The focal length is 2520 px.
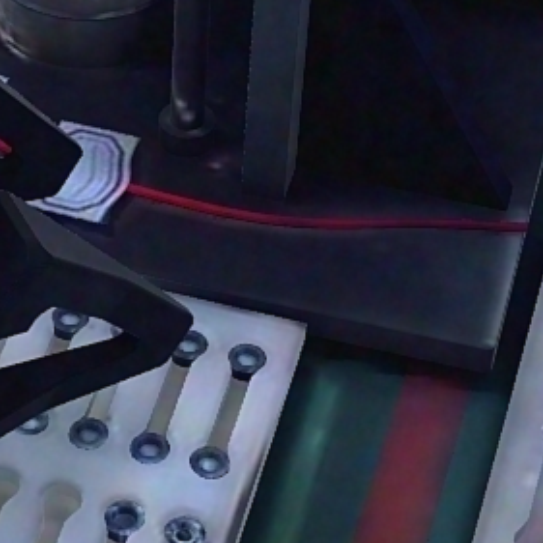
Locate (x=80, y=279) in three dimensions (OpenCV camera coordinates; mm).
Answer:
(-38, 2, 494)

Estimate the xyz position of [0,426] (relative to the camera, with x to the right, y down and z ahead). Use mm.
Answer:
(-56, 32, 519)

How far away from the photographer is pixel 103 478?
2.015 ft

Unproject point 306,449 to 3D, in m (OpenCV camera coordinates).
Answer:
(0.009, 0.045, 0.645)

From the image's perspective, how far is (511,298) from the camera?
68.8 centimetres

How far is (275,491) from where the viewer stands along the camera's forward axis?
634 mm

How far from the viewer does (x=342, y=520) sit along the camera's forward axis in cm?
62.9

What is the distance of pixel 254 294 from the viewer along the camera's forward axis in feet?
2.163

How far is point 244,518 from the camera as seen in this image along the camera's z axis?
612 millimetres

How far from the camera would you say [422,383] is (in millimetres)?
663

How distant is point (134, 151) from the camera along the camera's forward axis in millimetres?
696

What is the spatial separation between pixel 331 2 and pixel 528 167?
84 millimetres

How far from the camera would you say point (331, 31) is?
0.659 m
